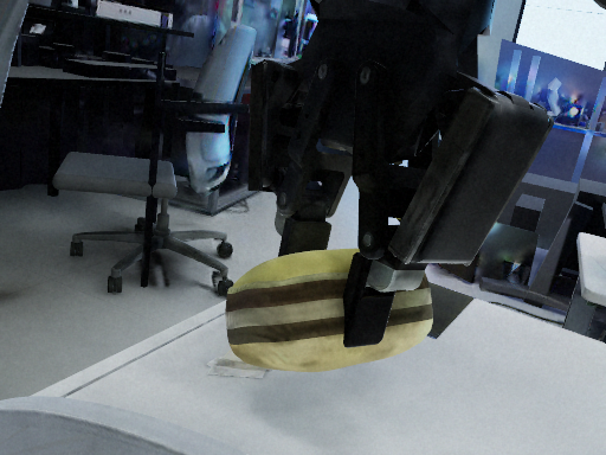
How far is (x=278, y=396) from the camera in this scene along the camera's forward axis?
263 mm

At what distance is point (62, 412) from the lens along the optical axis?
169 millimetres

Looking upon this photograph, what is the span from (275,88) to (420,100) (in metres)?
0.083

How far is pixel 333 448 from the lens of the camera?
235 mm

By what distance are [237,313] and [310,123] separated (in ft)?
0.262

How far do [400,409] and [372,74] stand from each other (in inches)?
6.13

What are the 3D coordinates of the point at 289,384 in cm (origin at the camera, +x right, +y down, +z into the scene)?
(-0.6, 7.4, 27.4)

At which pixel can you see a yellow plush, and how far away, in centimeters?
[265, 322], 21.0 centimeters

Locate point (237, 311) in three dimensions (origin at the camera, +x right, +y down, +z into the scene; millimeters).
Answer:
(-25, 32, 222)

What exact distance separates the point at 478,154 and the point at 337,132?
0.070m

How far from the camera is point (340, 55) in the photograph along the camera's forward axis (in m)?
0.226

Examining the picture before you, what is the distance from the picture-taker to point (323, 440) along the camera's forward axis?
23.9cm

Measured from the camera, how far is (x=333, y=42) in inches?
9.06

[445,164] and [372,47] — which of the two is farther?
[372,47]

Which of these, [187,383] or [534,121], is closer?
[534,121]

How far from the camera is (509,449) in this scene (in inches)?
10.02

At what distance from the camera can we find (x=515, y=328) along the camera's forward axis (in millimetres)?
380

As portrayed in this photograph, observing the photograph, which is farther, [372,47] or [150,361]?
[150,361]
